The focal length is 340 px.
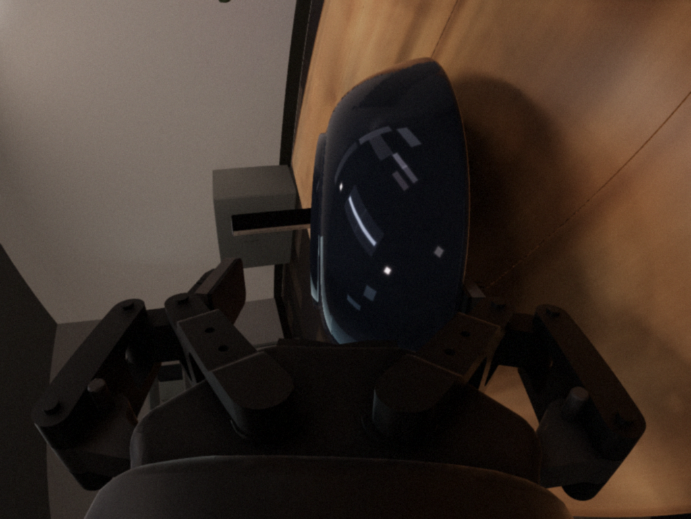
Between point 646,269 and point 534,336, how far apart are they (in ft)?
0.21

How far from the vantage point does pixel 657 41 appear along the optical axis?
0.07 meters

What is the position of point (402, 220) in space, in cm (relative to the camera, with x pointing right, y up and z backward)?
(1.9, 1.3, -11.4)

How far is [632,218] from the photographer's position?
101 millimetres

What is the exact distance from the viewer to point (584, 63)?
106 millimetres

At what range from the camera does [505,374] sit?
0.18 m

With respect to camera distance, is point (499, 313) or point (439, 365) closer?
point (439, 365)

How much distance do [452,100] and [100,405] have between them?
14.5 cm

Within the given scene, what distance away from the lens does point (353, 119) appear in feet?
0.44

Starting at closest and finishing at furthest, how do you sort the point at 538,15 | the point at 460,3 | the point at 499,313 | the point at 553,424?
the point at 553,424
the point at 499,313
the point at 538,15
the point at 460,3

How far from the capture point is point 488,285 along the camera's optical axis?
0.632ft

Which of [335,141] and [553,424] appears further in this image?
[335,141]

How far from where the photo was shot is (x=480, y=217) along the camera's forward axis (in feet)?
0.63

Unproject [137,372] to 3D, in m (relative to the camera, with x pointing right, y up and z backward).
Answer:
(-0.068, -0.037, -0.093)

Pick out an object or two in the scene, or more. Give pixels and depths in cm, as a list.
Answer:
- dark blue dish (383, 132): 12.1 cm
- eraser (304, 215): 48.7 cm

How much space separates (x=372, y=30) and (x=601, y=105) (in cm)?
25.1

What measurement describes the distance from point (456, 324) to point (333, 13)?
442 mm

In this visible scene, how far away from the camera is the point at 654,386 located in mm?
91
